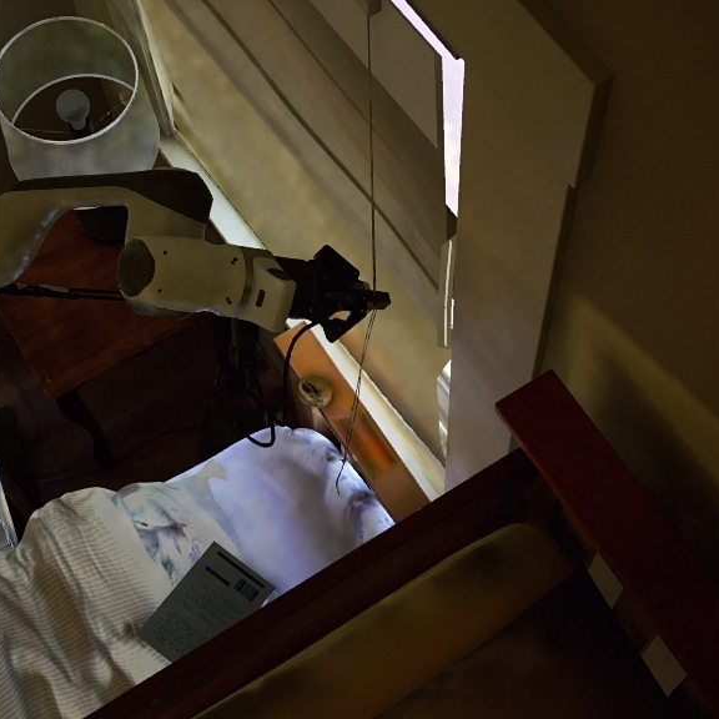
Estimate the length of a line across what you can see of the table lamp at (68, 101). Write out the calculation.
Physical size ≈ 25.3 cm
Edges: (0, 121), (143, 81)
Size in pixels = sqrt((143 - 0)^2 + (121 - 81)^2) = 148 px
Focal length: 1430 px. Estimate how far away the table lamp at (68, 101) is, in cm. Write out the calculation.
Distance from the camera = focal length * physical size / size in pixels = 1430 * 25.3 / 148 = 244.5 cm
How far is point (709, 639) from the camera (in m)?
1.221
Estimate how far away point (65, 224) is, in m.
2.924
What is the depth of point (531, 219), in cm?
131.0
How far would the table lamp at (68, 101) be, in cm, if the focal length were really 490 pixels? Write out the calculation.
Distance from the camera = focal length * physical size / size in pixels = 490 * 25.3 / 148 = 83.8 cm
